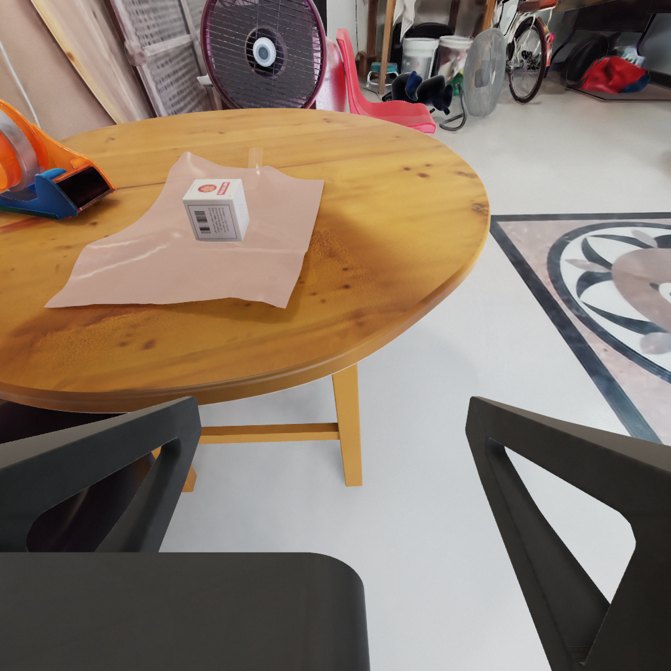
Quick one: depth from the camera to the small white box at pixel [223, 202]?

The small white box at pixel [223, 202] sits about 30.0 cm away.

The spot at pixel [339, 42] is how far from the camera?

115.8 cm, roughly.

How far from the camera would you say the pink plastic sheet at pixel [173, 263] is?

Estimated at 30.1 cm.

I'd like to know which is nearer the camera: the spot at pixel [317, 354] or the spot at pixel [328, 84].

The spot at pixel [317, 354], it seems.

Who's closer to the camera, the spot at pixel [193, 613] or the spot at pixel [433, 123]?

The spot at pixel [193, 613] is the nearer one.

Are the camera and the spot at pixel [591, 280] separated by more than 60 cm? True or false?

True

